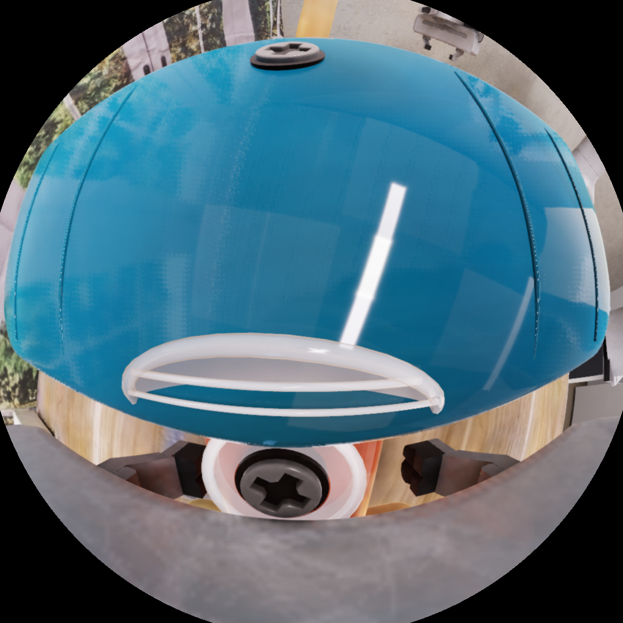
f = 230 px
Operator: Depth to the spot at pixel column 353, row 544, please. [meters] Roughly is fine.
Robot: 0.02 meters
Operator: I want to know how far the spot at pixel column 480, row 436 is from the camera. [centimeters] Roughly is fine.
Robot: 14 centimeters
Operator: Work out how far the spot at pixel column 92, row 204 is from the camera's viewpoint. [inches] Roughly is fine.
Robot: 1 inch
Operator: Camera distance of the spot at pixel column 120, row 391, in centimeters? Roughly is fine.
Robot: 3 centimeters
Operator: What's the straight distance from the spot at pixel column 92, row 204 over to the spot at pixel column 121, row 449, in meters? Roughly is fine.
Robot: 0.23 meters
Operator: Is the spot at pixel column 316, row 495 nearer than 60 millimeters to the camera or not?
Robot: yes
